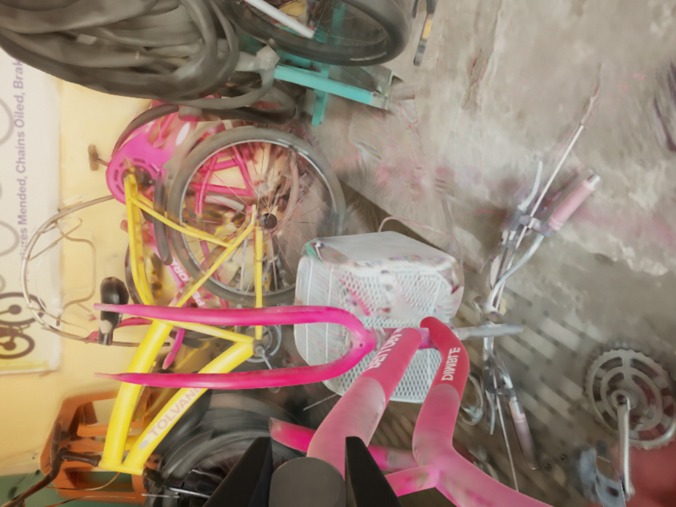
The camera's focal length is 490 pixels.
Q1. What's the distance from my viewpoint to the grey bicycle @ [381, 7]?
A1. ~102.7 centimeters

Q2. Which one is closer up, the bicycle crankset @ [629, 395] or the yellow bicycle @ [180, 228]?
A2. the bicycle crankset

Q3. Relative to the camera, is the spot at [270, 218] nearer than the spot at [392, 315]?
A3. no

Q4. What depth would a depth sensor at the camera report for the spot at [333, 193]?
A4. ~154.8 centimeters

